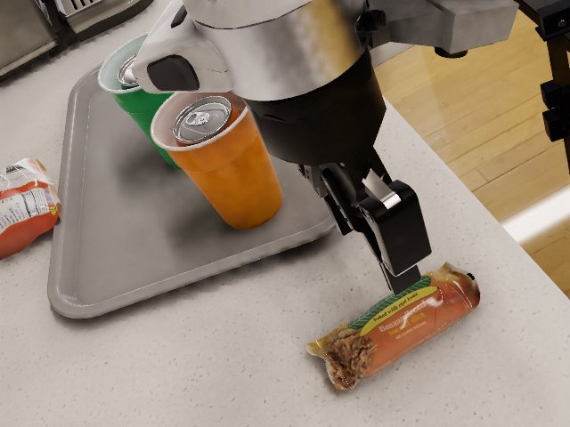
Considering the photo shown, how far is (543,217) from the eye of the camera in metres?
1.757

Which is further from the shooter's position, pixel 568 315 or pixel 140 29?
pixel 140 29

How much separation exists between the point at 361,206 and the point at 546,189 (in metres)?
1.437

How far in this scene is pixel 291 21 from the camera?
0.396 m

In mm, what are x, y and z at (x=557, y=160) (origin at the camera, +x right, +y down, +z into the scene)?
(598, -116, 1851)

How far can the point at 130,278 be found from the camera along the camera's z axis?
76.4 centimetres

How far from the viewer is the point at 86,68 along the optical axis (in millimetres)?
1071

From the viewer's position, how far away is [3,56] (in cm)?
107.9

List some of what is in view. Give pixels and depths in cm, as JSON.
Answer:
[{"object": "wrapped snack bar", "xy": [444, 288], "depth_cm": 60.9}]

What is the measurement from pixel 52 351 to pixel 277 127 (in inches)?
15.06

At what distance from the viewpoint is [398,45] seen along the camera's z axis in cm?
234.7

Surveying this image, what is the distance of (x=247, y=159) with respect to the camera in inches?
27.38

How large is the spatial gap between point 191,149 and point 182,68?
0.221 metres

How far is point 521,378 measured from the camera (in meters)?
0.564

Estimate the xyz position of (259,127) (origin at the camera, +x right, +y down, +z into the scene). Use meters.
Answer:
(-0.014, -0.048, 0.472)

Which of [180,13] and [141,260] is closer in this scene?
[180,13]

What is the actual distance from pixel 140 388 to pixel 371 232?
0.272 m

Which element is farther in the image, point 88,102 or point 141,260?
point 88,102
